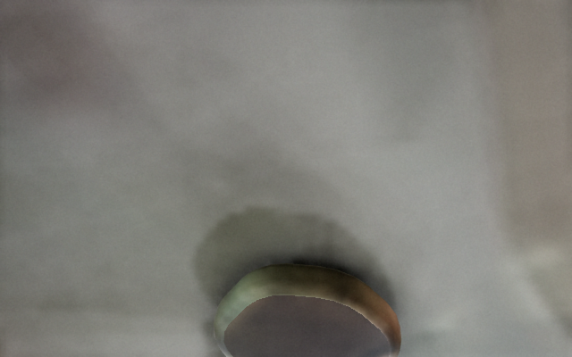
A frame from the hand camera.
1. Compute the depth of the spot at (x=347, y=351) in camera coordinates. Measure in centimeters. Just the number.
10.8
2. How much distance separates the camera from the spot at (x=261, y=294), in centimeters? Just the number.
10.1
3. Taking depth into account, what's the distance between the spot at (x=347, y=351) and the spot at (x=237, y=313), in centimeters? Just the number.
2.0
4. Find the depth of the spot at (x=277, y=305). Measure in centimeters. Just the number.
10.2
